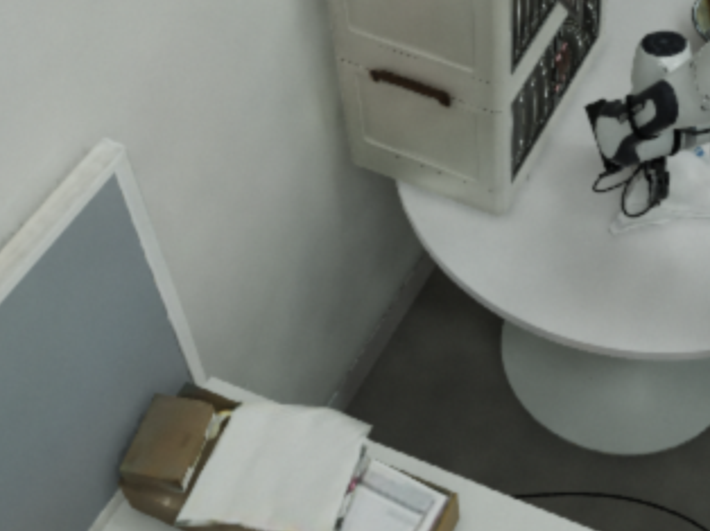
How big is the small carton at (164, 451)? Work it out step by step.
Actual size ≈ 13.2 cm
Edge pixels: (150, 485), (187, 397)
Size in pixels = √((187 − 150)² + (485 − 397)²) = 95 px
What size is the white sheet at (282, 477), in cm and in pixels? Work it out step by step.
Actual size ≈ 20.5 cm
Edge pixels: (212, 452), (343, 499)
Size in pixels = √((343 − 212)² + (499 − 452)²) = 139 px
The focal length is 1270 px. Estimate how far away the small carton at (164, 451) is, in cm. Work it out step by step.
Depth = focal length × actual size / size in pixels = 1270 × 13.2 / 95 = 176.5 cm
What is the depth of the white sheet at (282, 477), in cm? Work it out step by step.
Depth = focal length × actual size / size in pixels = 1270 × 20.5 / 139 = 187.3 cm
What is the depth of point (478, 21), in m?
1.825
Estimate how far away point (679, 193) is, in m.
2.149
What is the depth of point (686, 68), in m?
1.663
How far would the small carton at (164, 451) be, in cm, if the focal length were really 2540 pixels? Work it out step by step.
Depth = focal length × actual size / size in pixels = 2540 × 13.2 / 95 = 352.9 cm
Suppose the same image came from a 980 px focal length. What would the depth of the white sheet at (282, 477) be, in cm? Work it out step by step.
Depth = focal length × actual size / size in pixels = 980 × 20.5 / 139 = 144.5 cm
